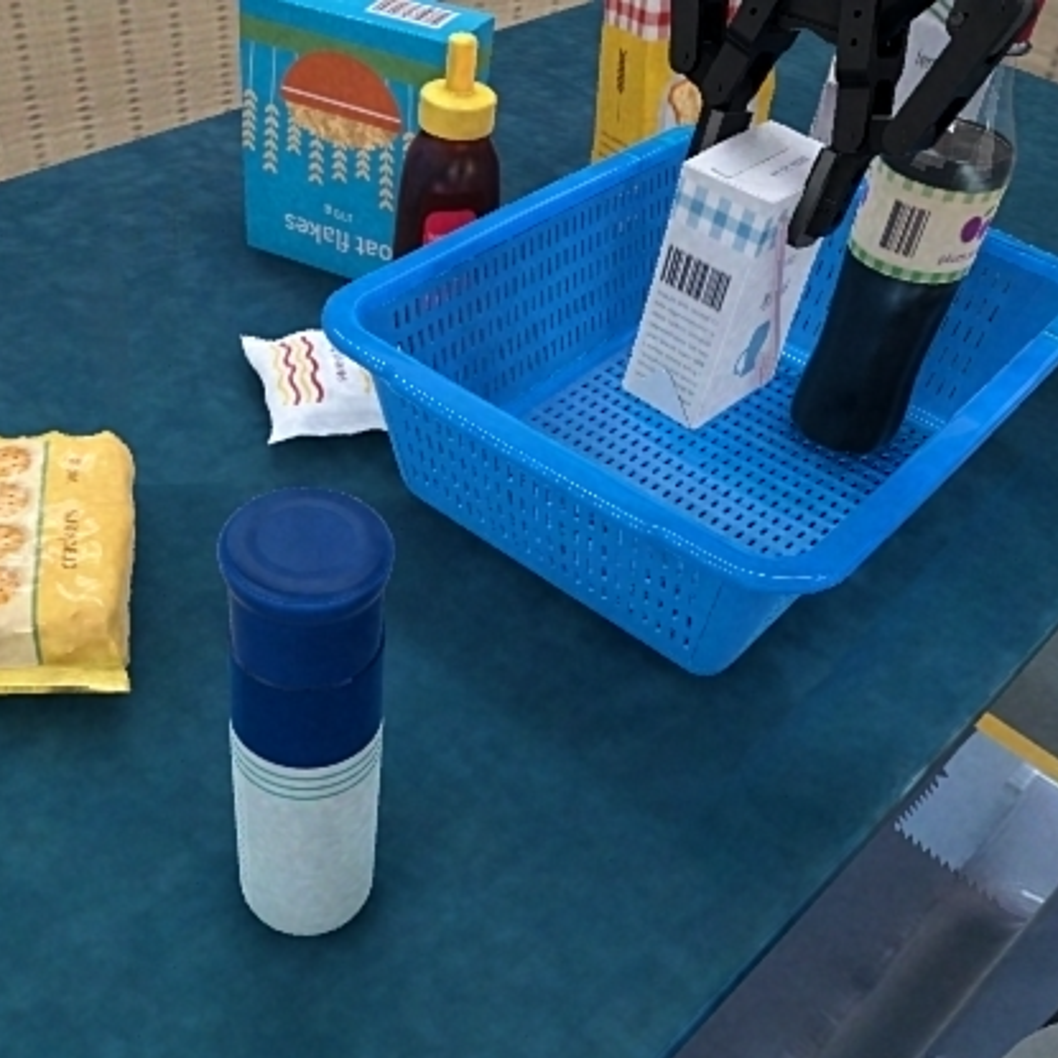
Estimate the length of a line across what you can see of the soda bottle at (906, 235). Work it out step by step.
Real size ≈ 6.0 cm
Endpoints: (856, 214), (971, 264)
Apparent size = √((971 − 856)² + (264 − 214)²) = 125 px
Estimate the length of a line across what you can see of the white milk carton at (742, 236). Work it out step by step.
Real size ≈ 12.5 cm
Endpoints: (690, 427), (774, 122)
Apparent size = √((774 − 690)² + (427 − 122)²) = 316 px
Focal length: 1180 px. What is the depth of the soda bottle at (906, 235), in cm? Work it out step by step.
Distance from the camera = focal length × real size / apparent size = 1180 × 6.0 / 125 = 56.6 cm
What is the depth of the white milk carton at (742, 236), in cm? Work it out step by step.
Distance from the camera = focal length × real size / apparent size = 1180 × 12.5 / 316 = 46.7 cm
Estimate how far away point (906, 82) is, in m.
0.72
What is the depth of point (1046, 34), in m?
1.33
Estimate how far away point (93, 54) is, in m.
1.33
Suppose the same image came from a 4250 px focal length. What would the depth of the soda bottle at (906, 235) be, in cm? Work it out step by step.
Distance from the camera = focal length × real size / apparent size = 4250 × 6.0 / 125 = 204.0 cm
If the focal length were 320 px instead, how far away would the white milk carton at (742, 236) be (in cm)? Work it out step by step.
Distance from the camera = focal length × real size / apparent size = 320 × 12.5 / 316 = 12.7 cm
